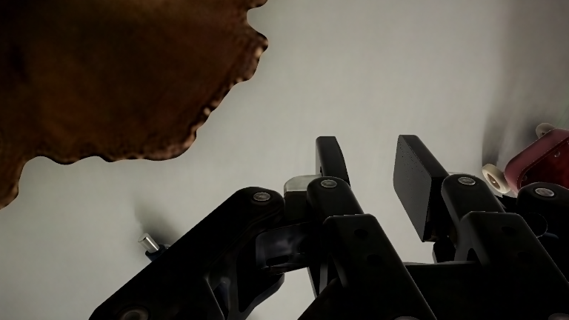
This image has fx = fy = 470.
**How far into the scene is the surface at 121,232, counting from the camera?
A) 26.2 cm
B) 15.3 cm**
A

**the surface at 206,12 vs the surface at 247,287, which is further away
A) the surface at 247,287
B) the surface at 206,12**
B

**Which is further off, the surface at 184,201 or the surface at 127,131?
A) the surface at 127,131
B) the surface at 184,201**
B

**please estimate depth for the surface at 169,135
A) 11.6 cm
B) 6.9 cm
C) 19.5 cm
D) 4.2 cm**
C

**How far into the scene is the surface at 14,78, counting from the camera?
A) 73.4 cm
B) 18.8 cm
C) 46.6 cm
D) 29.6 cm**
B

